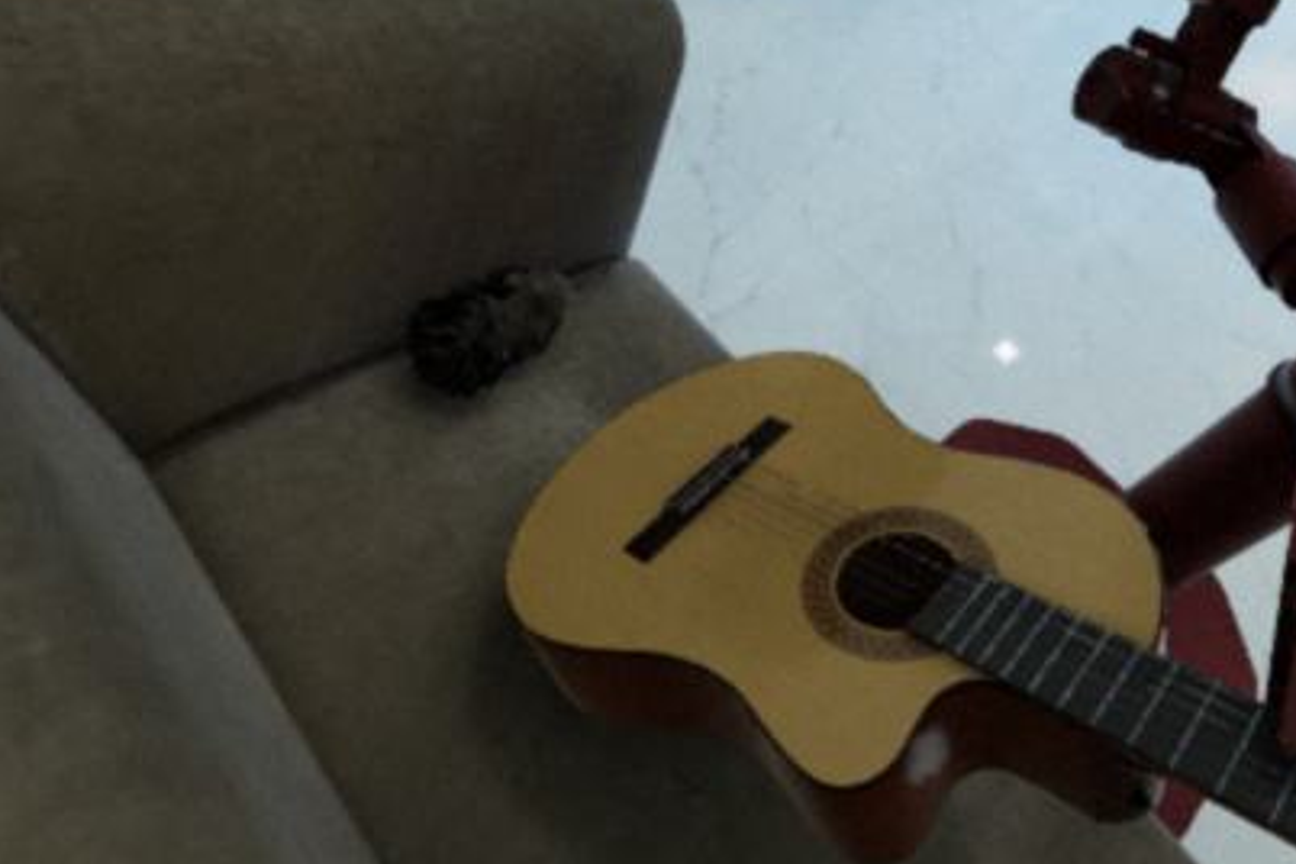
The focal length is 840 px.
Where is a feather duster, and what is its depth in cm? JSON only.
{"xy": [485, 346], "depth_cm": 81.6}
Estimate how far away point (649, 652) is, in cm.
57.8
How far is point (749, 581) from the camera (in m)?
0.603
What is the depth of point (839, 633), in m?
0.547
